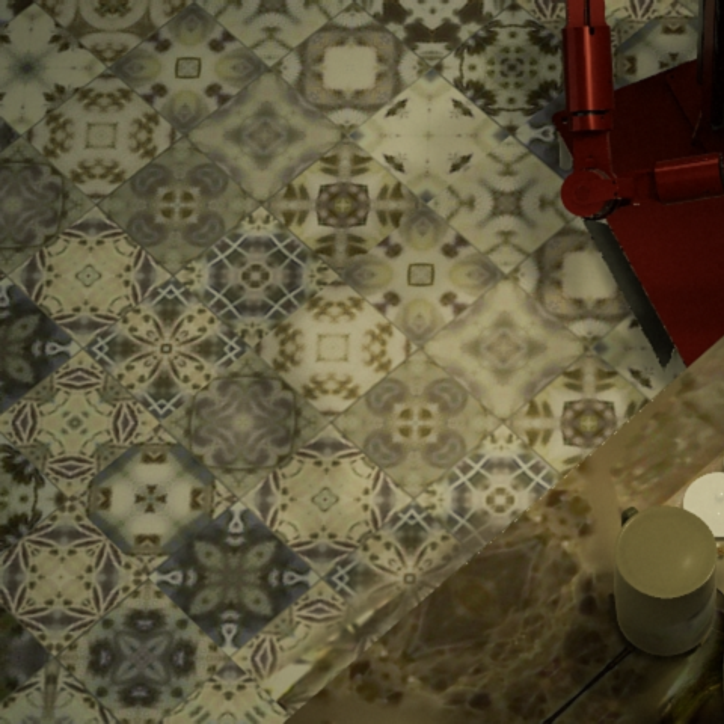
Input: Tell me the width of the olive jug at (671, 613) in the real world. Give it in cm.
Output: approximately 13 cm
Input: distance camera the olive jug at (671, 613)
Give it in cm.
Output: approximately 449 cm
